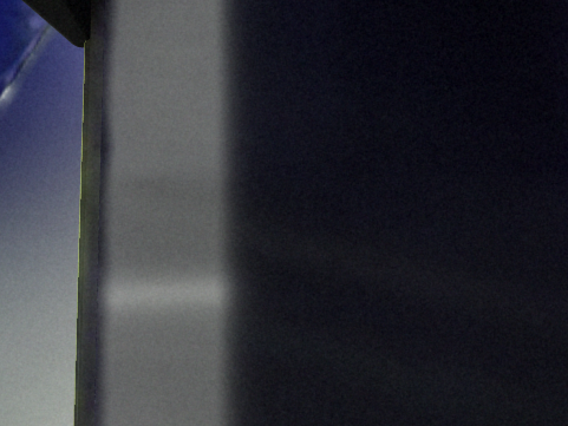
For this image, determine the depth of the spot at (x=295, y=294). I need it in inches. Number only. 5
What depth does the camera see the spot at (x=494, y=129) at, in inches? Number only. 6
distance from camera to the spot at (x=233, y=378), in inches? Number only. 5
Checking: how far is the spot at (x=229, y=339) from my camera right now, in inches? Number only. 5
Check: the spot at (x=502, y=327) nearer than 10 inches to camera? Yes.
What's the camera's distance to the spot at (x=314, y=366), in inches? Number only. 5
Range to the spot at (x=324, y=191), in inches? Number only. 5
